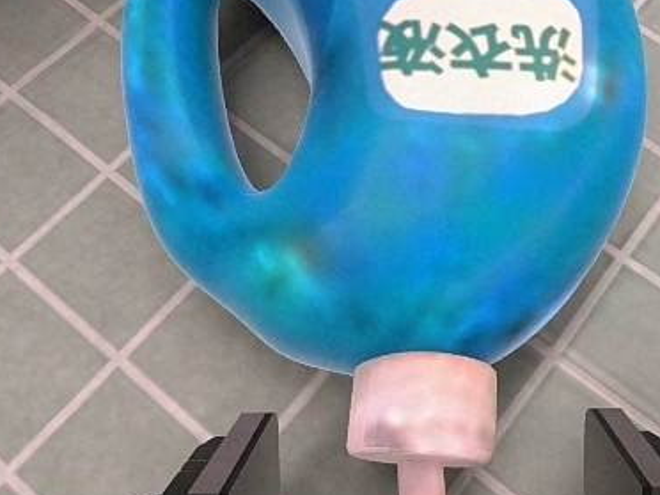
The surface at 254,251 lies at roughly 6 inches from the camera.
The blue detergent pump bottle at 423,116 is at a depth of 6 inches.
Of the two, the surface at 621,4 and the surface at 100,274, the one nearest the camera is the surface at 621,4.
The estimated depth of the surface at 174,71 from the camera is 7 inches.
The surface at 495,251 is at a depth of 5 inches.
